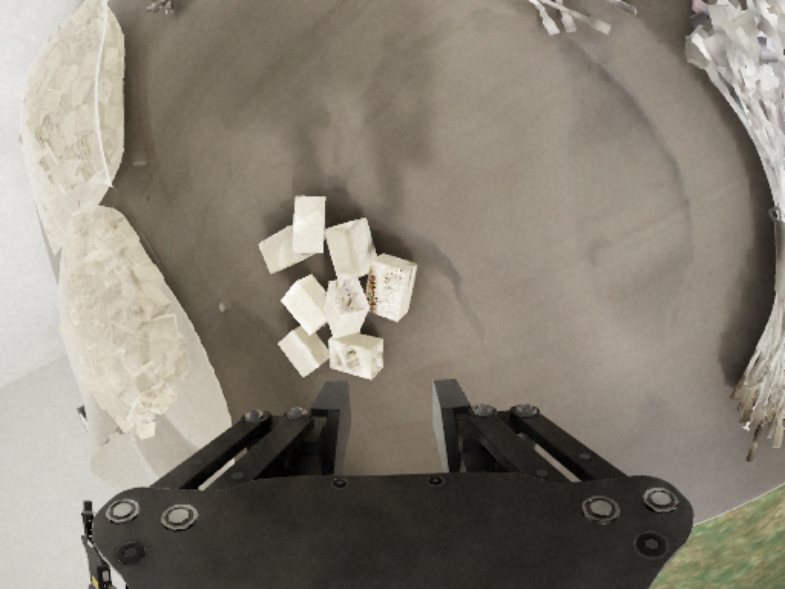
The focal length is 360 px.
### camera view, up or down, to get the fingers pointed at point (x=147, y=430)
Down, toward point (x=147, y=430).

### Find the left/right offset of the loose cream connector block at (x=359, y=358) relative to the tips of the gripper.
Best guess: 1.6 cm to the left.

### Sideways distance, fingertips to point (x=351, y=284)?
My estimate is 1.8 cm to the left.

### How far must the fingertips go to be at point (x=305, y=361)?
9.7 cm from the fingertips.

### lateral offset of point (x=147, y=430) from the gripper fingers?
Roughly 25.5 cm to the left for point (x=147, y=430).

### What distance along the pointing axis separates the jaws from the loose cream connector block at (x=359, y=358)?
I'd say 6.8 cm.

